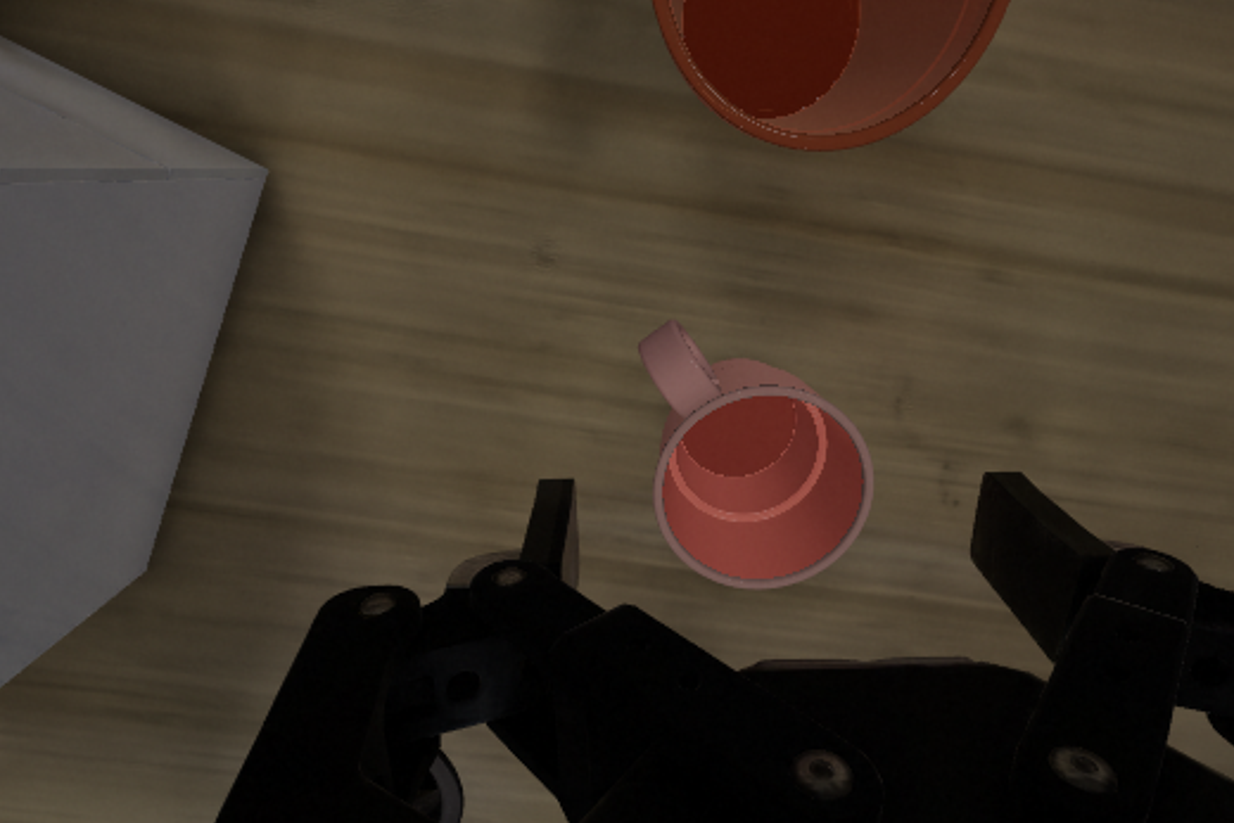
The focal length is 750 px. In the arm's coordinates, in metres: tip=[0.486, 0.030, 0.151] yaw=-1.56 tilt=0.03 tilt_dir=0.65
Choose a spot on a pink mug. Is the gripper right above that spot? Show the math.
Pink mug: pixel (767, 449)
Where the gripper would land: (723, 380)
Offset right in the image ≈ 0.018 m
Offset up in the image ≈ -0.025 m
Image right, in the arm's axes = (cos(yaw), sin(yaw)) = (cos(-1.56), sin(-1.56)) = (0.011, -1.000)
Image up, in the arm's axes = (-sin(yaw), cos(yaw)) = (1.000, 0.011)
Move = offset right · image right + offset up · image up = 0.018 · (0.011, -1.000) + (-0.025) · (1.000, 0.011) = (-0.025, -0.018) m
New position = tip + move = (0.486, 0.030) + (-0.025, -0.018) = (0.461, 0.012) m
Length of the move = √((-0.025)² + (-0.018)²) = 0.031 m
Lined up (within 0.02 m)? 0.031 ≥ 0.02, so no
